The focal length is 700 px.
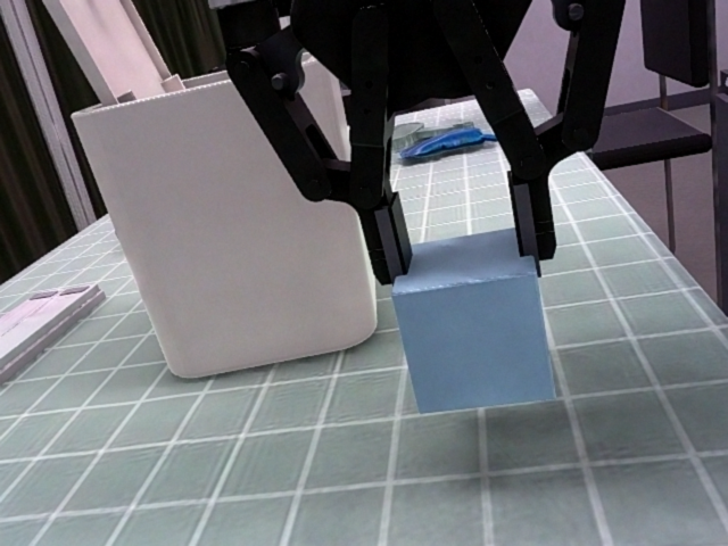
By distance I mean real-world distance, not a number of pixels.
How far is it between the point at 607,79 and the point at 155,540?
0.806 ft

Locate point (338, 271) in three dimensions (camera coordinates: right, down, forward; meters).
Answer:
(-0.014, -0.001, 0.392)

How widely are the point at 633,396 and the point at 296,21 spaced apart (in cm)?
21.2

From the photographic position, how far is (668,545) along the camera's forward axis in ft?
0.749

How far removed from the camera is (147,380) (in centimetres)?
43.0

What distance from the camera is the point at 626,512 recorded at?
24.6cm

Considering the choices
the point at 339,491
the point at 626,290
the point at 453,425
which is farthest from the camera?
the point at 626,290

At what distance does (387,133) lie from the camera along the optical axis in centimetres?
24.7

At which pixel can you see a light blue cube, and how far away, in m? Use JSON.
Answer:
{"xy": [464, 331], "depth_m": 0.250}

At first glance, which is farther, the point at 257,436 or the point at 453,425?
the point at 257,436

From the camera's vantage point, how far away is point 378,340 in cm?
41.4

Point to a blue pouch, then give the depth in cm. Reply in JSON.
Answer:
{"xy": [429, 147], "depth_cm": 82.9}

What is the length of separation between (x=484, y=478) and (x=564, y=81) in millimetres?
155

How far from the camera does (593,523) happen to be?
244 mm

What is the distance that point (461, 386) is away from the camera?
259mm

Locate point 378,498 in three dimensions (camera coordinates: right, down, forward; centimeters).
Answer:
(0.6, 9.1, 28.1)

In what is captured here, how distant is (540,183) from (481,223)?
0.332 m

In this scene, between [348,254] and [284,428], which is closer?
[284,428]

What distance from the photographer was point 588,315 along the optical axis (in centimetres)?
38.7
